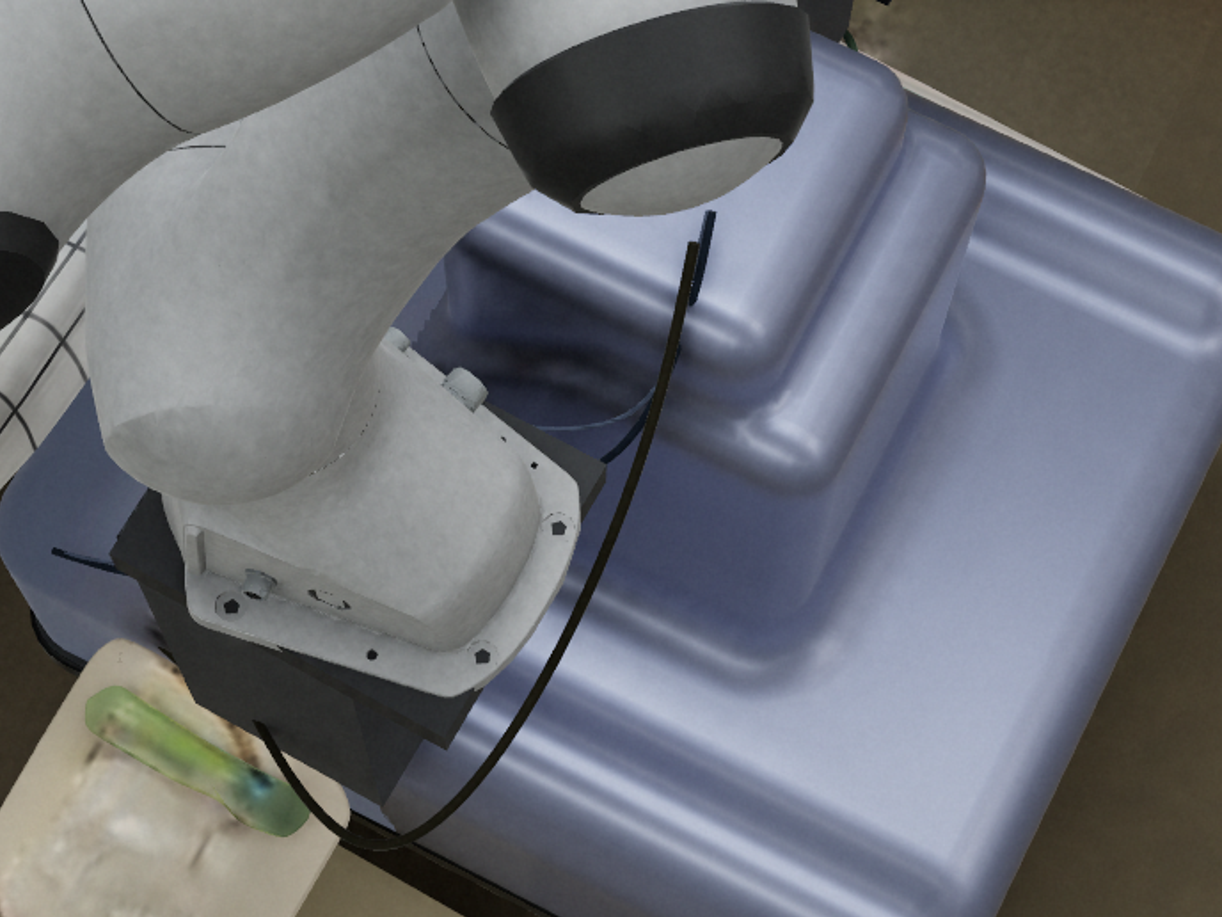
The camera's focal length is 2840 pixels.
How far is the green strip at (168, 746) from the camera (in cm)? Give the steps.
Actual size ≈ 16.9 cm
Edge pixels: (87, 699), (303, 825)
Size in pixels = √((303 - 87)² + (825 - 699)²) = 250 px
Depth = focal length × actual size / size in pixels = 2840 × 16.9 / 250 = 192.0 cm
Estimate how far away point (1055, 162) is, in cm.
196.6
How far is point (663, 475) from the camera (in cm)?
166.0
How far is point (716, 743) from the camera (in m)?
1.84
